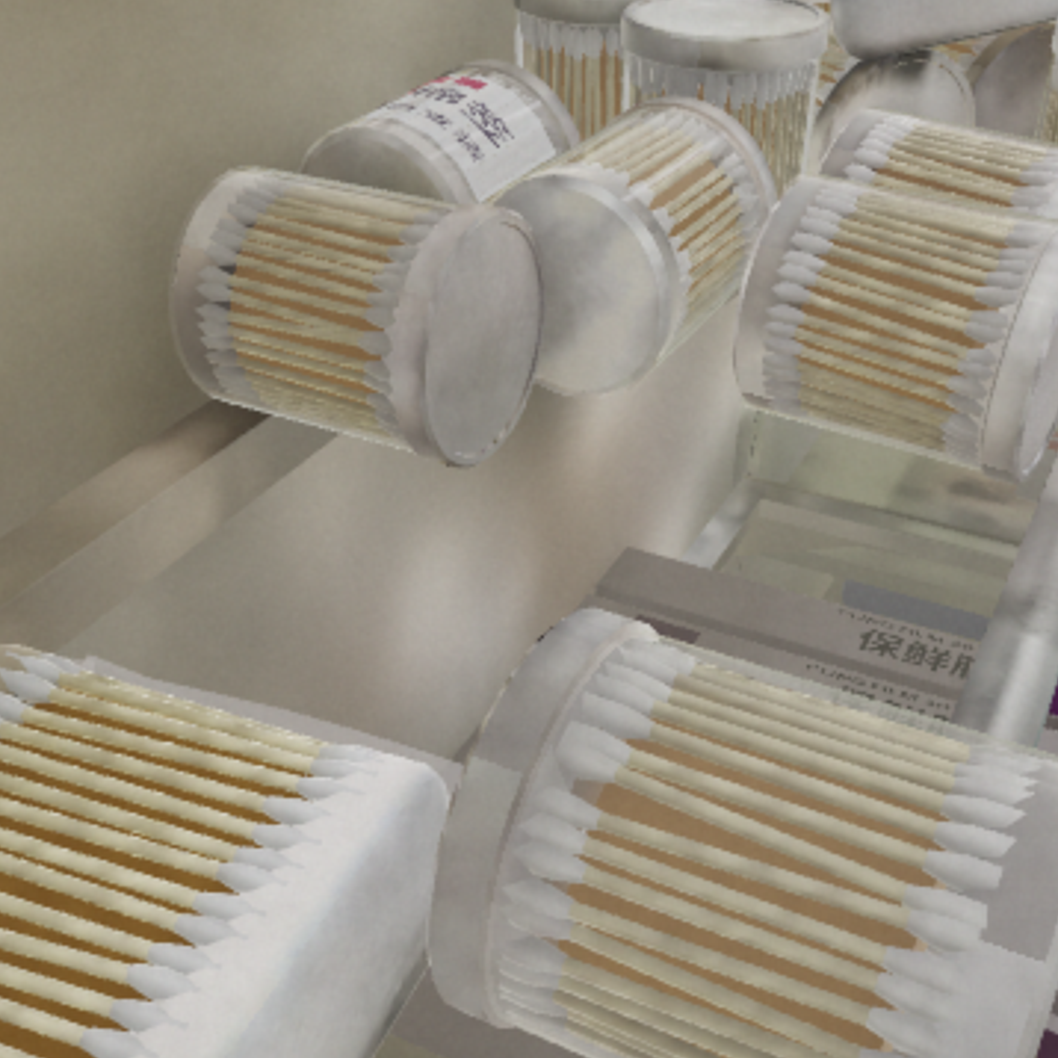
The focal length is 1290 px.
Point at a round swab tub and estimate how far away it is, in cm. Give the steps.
Position in the image: (870, 264)
Edge pixels: (877, 442), (947, 198)
Size in pixels = sqrt((947 - 877)**2 + (442 - 198)**2) = 254 px
Actual size ~ 5.6 cm
Depth = focal length * actual size / size in pixels = 1290 * 5.6 / 254 = 28.4 cm
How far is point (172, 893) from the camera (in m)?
0.159
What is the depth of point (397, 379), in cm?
28.0
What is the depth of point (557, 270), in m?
0.320
